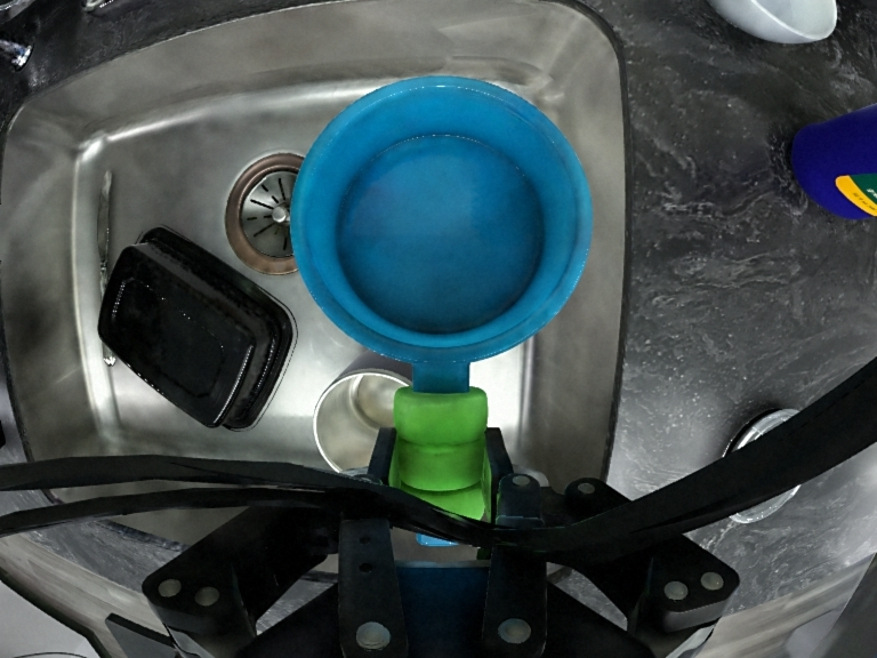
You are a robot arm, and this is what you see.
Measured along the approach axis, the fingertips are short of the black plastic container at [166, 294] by 17.1 centimeters.
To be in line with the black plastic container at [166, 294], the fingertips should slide 24.6 centimeters left.
